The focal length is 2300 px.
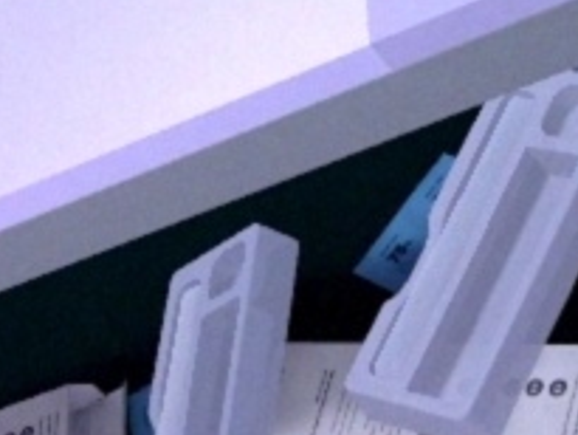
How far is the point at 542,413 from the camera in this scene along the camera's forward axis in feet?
4.368

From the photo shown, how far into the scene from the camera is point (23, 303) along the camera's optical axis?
166.1 cm

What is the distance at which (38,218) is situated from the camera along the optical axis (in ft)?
3.356

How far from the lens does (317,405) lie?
142.3 cm

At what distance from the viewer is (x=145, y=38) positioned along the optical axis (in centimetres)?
101.3

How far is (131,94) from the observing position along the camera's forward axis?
999 mm

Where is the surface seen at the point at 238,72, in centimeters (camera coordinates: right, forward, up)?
(-2.1, 97.0, 6.1)

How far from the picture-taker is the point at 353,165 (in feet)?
5.119

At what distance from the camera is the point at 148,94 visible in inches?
39.08

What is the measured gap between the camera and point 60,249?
104.2 centimetres
